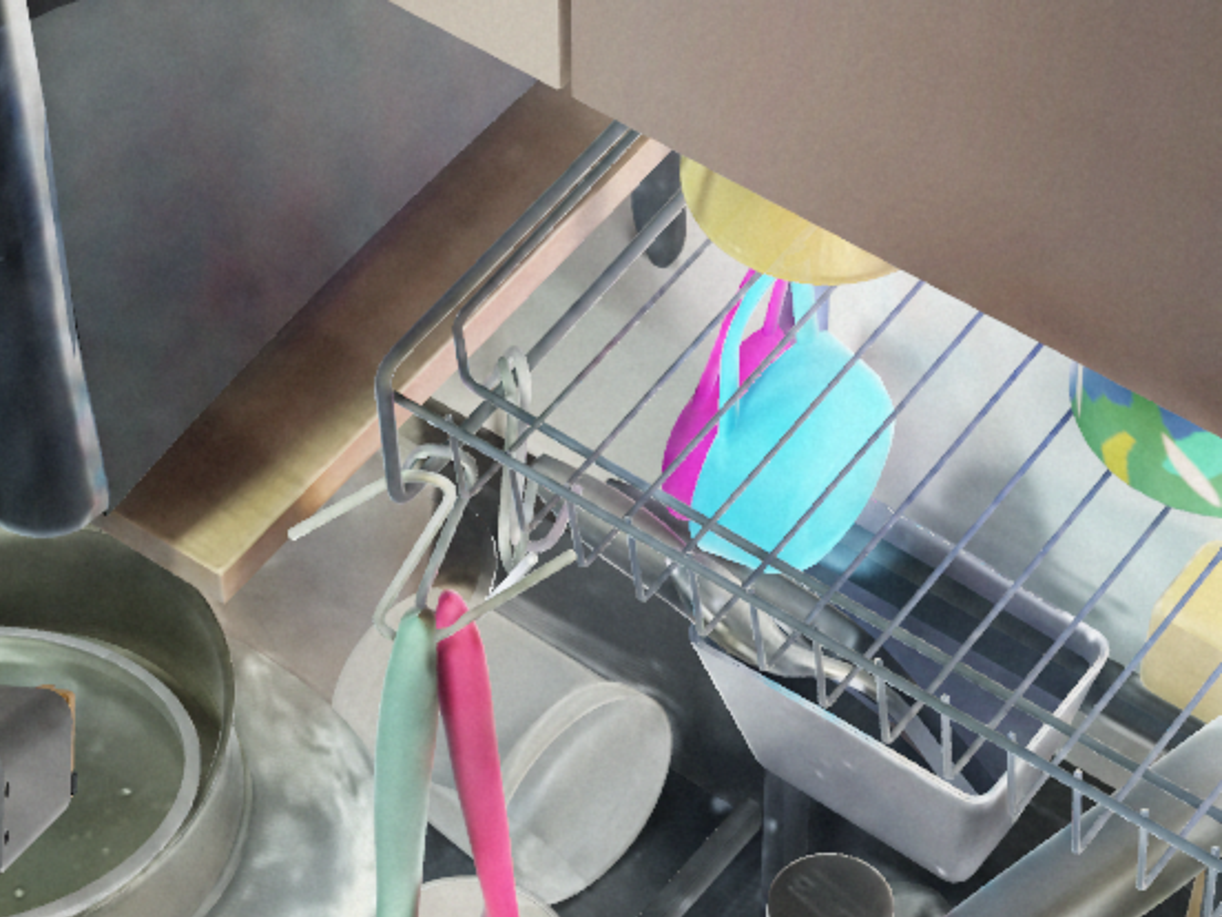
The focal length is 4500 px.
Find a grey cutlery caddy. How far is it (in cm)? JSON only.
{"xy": [930, 814], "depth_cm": 144.1}
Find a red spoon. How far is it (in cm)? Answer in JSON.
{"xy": [470, 749], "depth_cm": 129.5}
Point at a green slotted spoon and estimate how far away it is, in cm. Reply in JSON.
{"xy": [417, 647], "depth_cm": 125.7}
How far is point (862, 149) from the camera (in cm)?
95.9
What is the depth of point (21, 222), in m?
1.172
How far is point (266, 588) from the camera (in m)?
1.714
